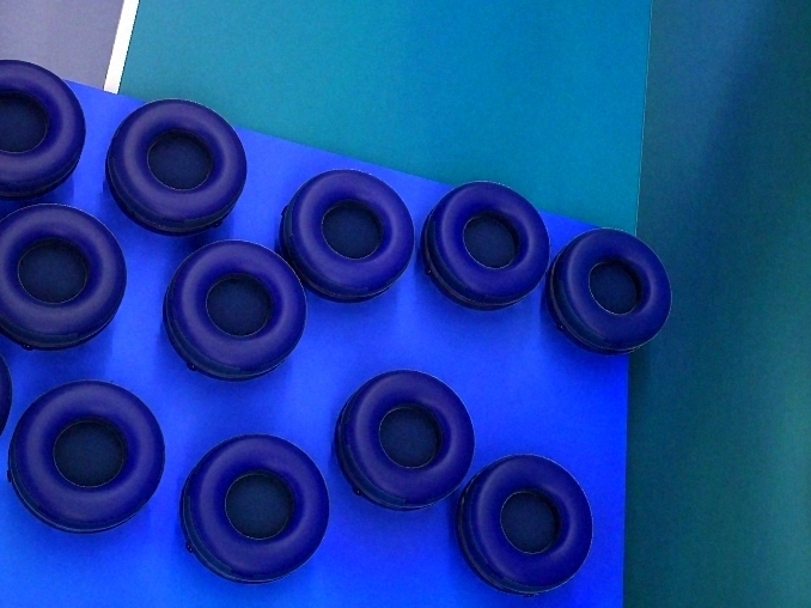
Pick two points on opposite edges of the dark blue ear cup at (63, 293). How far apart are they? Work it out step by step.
Actual size ≈ 8.1 cm
Opposite edges: (63, 204), (63, 350)
Size in the image = 350 - 204 = 146 px
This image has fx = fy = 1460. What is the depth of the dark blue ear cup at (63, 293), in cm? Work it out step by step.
Distance from the camera = focal length · actual size / size in the image = 1460 · 8.1 / 146 = 81.0 cm
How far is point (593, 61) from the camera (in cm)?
104.1
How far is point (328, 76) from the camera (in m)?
0.959
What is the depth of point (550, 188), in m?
0.990
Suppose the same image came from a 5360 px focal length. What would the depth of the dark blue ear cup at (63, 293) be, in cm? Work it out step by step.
Distance from the camera = focal length · actual size / size in the image = 5360 · 8.1 / 146 = 297.4 cm
